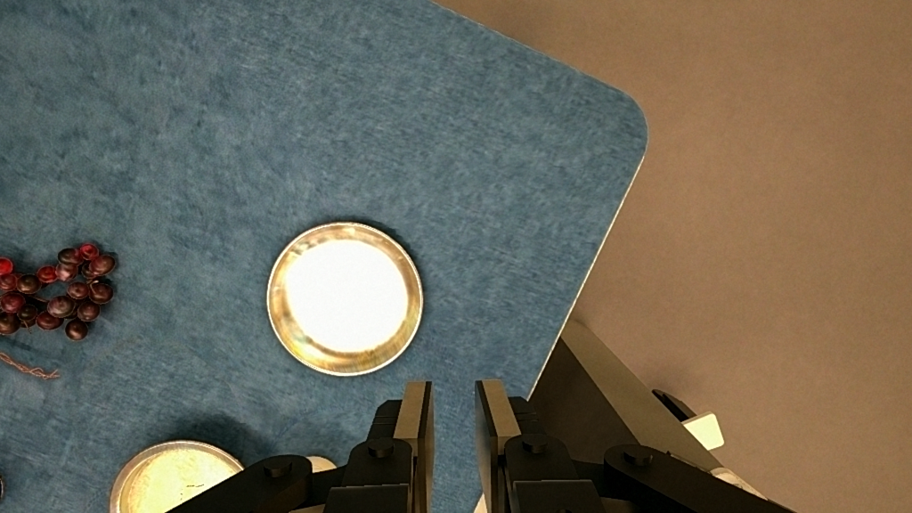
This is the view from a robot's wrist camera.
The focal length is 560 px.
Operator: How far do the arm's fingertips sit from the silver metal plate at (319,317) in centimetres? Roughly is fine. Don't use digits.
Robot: Thirty-nine centimetres.
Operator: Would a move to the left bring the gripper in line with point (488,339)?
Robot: No.
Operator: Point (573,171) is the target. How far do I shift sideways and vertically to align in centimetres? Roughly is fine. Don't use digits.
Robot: Right by eleven centimetres / up by seven centimetres.
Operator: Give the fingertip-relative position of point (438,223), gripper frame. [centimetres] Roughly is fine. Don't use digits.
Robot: Left by one centimetre / up by three centimetres / forward by thirty-seven centimetres.
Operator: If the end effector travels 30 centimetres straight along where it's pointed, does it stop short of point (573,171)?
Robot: Yes.
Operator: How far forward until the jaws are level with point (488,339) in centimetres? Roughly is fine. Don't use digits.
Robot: Thirty-seven centimetres.
